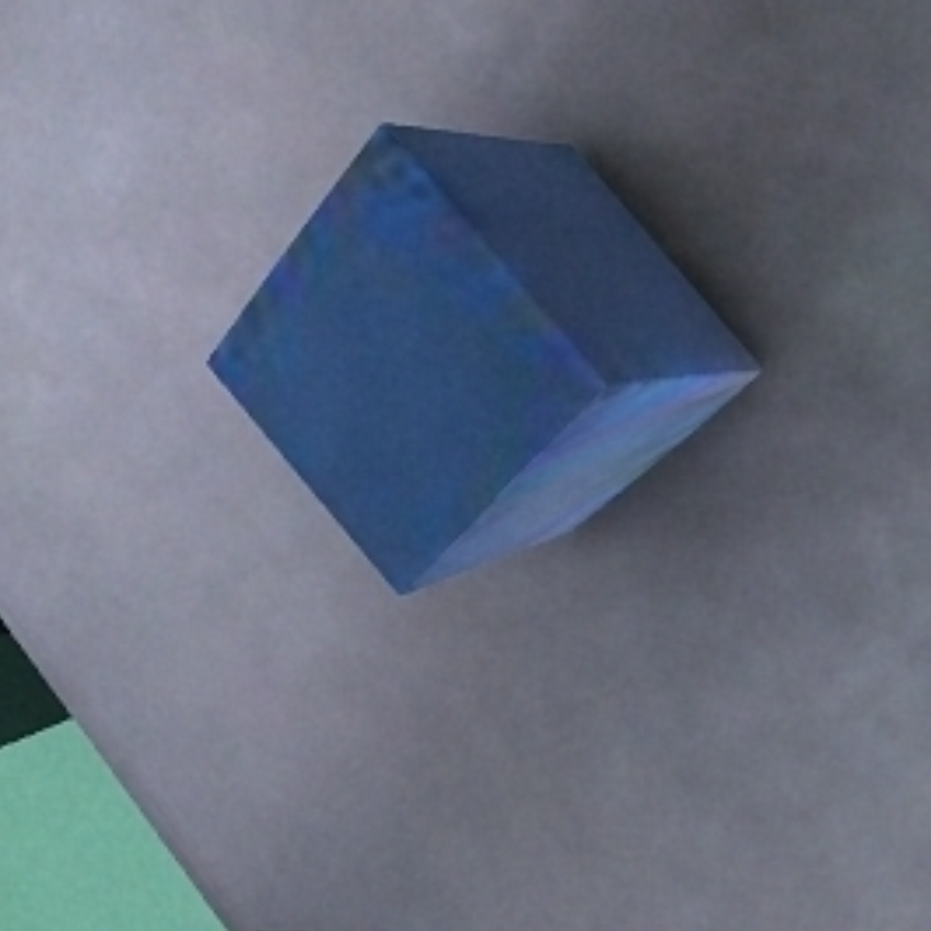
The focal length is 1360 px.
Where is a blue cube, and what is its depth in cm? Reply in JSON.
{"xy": [474, 351], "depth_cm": 25.6}
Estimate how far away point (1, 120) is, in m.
0.40
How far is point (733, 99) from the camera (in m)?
0.30
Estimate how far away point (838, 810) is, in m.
0.33
